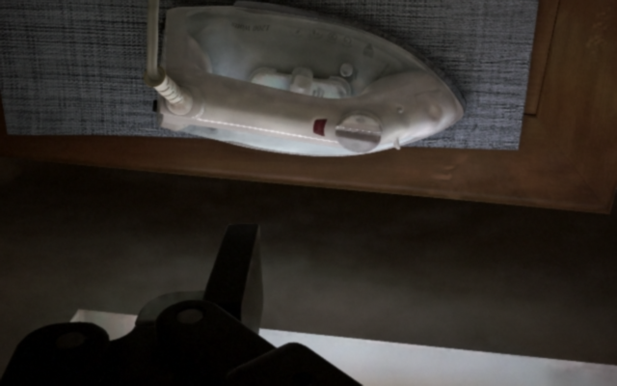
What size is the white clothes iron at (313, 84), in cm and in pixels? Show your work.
Physical span ~ 24.0 cm
Endpoints: (161, 56), (464, 113)
Span in pixels = sqrt((464 - 161)**2 + (113 - 56)**2) = 308 px
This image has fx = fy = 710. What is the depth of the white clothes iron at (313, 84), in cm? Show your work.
Distance = focal length * physical span / span in pixels = 710 * 24.0 / 308 = 55.3 cm
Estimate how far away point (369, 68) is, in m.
0.540
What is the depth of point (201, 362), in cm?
10.5
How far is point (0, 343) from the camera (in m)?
0.499
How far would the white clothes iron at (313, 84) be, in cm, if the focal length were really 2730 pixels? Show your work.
Distance = focal length * physical span / span in pixels = 2730 * 24.0 / 308 = 212.7 cm
